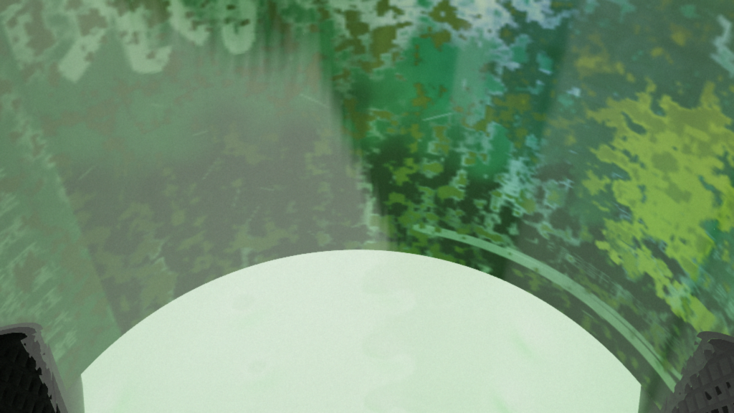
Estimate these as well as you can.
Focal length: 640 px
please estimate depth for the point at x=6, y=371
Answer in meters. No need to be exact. 0.05 m
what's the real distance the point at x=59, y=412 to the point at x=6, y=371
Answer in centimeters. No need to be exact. 1 cm
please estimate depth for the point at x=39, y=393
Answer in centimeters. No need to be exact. 6 cm
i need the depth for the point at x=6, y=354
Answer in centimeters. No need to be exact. 5 cm
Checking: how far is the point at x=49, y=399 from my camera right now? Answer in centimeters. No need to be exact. 6 cm
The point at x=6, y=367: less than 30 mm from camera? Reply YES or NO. NO
